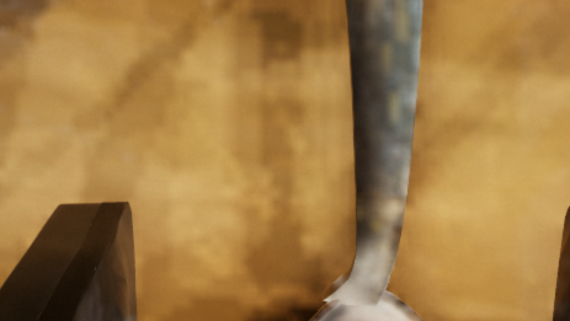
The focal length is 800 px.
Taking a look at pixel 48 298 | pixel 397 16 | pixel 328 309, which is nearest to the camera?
pixel 48 298

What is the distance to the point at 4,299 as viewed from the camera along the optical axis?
0.058m

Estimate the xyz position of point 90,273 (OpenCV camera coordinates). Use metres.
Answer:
(-0.015, 0.008, 0.060)

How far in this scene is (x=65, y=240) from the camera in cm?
6.7

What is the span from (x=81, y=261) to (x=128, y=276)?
0.013 meters

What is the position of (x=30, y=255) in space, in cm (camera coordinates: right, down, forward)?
(-2.1, 0.8, 6.5)

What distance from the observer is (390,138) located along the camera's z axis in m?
0.091

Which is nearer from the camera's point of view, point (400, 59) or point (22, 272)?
point (22, 272)

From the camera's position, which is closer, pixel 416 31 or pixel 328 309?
pixel 416 31

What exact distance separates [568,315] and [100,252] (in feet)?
0.146

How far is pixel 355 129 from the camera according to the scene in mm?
90

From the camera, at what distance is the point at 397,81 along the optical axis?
88mm

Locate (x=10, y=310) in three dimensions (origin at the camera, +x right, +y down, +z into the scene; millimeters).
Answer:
(-19, 11, 56)

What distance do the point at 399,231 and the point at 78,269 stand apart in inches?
1.89

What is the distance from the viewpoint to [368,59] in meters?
0.086

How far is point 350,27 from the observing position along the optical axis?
0.085m

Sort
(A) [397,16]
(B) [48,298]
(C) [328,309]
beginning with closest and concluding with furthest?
(B) [48,298], (A) [397,16], (C) [328,309]

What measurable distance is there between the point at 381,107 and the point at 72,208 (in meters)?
0.035

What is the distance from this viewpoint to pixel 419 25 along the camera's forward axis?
85mm

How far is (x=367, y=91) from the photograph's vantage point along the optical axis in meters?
0.088

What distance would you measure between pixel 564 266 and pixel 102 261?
4.4 cm

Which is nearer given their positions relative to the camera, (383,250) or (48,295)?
(48,295)
